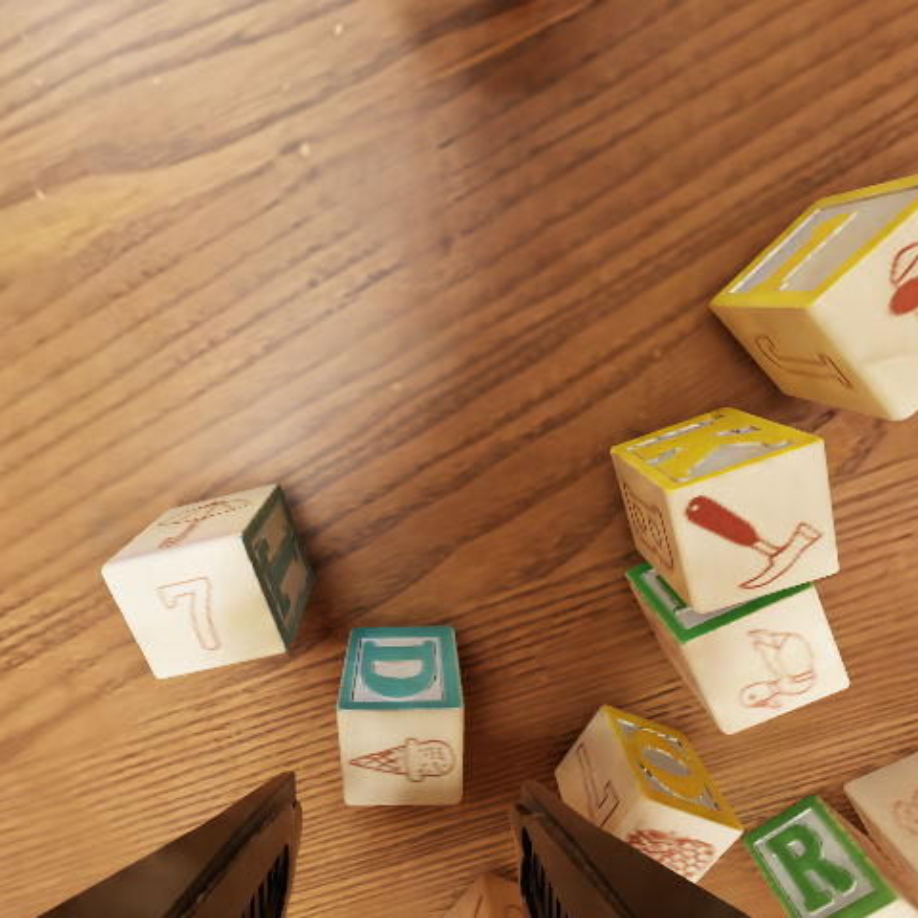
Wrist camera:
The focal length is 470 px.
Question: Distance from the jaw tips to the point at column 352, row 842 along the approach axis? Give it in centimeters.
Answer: roughly 4.8 centimeters

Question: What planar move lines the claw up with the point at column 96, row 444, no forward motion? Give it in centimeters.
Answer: left: 7.7 centimeters and up: 8.8 centimeters

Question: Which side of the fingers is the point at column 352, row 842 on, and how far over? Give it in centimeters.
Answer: left: 1.9 centimeters

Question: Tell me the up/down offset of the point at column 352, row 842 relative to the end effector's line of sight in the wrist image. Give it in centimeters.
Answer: down: 4.9 centimeters

